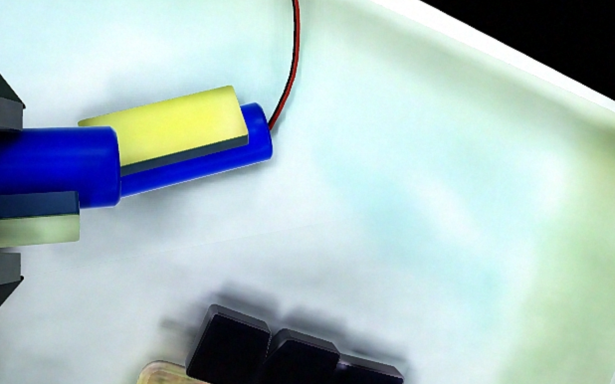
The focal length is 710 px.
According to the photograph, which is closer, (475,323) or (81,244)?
(81,244)

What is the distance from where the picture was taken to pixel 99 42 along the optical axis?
23.0 cm

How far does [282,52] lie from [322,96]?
0.067 ft

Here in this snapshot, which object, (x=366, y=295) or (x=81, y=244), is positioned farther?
(x=366, y=295)

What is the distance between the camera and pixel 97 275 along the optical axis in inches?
9.40

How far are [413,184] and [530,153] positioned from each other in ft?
0.155

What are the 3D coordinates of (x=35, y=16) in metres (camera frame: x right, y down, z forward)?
(-0.086, -0.055, 0.225)

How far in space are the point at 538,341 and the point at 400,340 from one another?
57 millimetres

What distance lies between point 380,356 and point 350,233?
48mm

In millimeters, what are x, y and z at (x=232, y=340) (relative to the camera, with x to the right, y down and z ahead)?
(-25, 50, 241)

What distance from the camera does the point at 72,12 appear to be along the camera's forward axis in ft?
0.745

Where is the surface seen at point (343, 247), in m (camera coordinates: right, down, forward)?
(0.013, 0.020, 0.256)

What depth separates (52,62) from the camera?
22.8 cm

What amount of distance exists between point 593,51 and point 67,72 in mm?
267

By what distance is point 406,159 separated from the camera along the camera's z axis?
0.257 meters

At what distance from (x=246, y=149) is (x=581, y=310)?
15.1 cm

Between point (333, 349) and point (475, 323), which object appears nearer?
point (333, 349)

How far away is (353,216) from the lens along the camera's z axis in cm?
25.5

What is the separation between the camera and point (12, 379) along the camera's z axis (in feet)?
0.778

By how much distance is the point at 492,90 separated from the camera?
260 millimetres

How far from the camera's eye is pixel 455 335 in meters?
0.269
